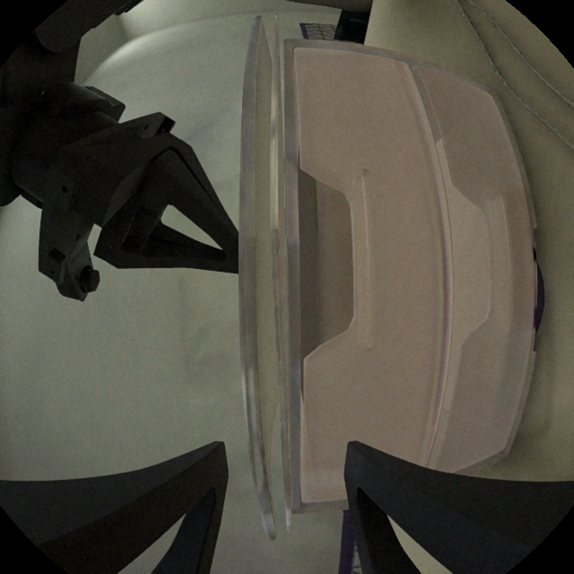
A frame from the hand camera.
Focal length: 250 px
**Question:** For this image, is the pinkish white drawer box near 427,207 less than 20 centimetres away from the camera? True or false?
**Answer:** true

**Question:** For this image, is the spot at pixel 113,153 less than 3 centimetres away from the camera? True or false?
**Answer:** false

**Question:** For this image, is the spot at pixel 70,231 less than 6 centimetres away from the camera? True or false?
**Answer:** false

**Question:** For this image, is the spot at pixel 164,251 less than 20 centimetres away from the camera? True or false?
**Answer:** true

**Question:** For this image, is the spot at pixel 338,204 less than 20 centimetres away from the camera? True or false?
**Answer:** true

